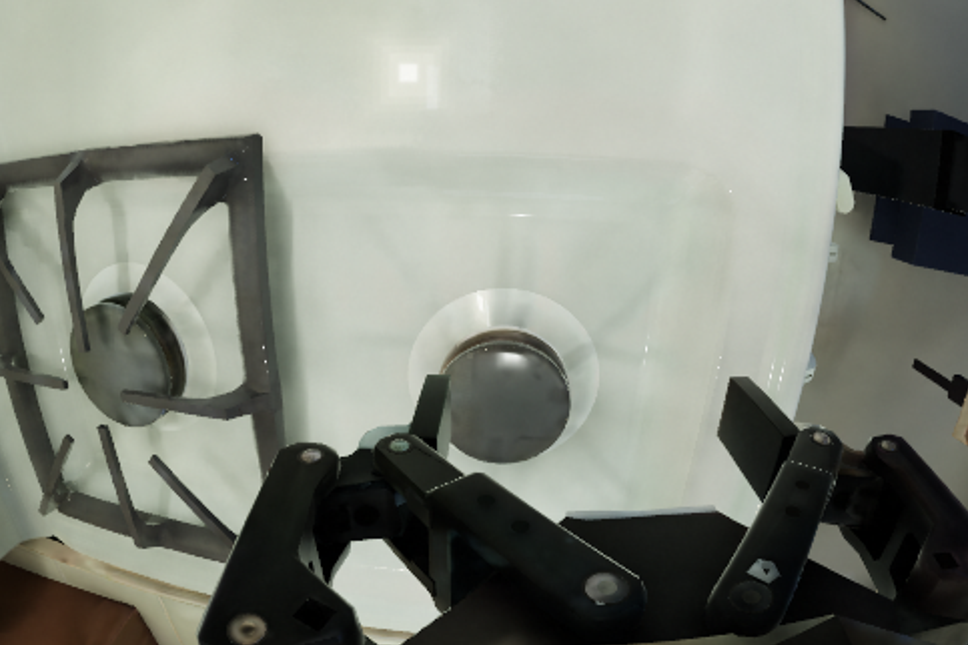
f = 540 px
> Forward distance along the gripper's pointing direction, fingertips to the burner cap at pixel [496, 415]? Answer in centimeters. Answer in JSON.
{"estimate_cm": 7.5}
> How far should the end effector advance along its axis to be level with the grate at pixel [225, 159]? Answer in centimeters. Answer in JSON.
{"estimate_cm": 6.4}
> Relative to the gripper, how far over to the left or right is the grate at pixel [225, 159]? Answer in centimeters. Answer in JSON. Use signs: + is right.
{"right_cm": -14.9}
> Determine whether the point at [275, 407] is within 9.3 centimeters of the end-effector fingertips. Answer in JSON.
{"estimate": false}
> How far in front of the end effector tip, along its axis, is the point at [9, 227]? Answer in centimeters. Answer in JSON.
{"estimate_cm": 9.4}
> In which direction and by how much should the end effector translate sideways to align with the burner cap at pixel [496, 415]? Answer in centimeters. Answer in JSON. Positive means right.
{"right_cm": -2.8}
